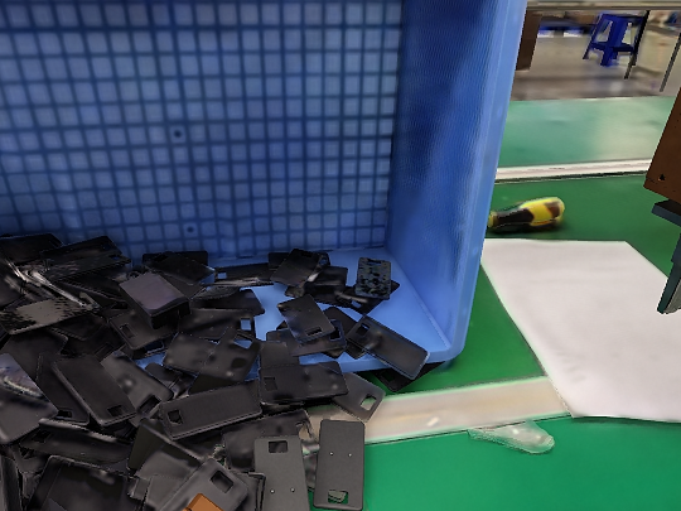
Report the depth value at the clear plastic scrap seen at [539, 440]. Use a full sentence. The camera sees the clear plastic scrap seen at [539, 440] at a depth of 395 mm.
Depth estimate for the black housing cover seen at [342, 467], please. Use a full sentence. From the lens, the black housing cover seen at [342, 467] is about 364 mm away.
How far does the camera sit from the point at [585, 430]? Use a full sentence. Seen from the camera, the point at [585, 430] lies at a depth of 410 mm.
Camera distance of the point at [336, 124]? Use a full sentence. From where the picture was taken, the point at [336, 124] is about 502 mm away.
i need the depth for the point at [208, 398]
Use a full sentence. The range from the camera to the point at [208, 398] is 367 mm.
Compute the depth of the point at [329, 343] in camera coordinates. Use a full sentence. Measured from the camera, the point at [329, 343] is 426 mm away.
I'd like to know the distance between the clear plastic scrap seen at [539, 440] and the black housing cover seen at [342, 467]. Use a full sentence. A straight line from the clear plastic scrap seen at [539, 440] to the black housing cover seen at [342, 467] would be 156 mm long.
Say the depth of the point at [110, 3]. Use a full sentence. The camera sees the point at [110, 3] at a depth of 410 mm.
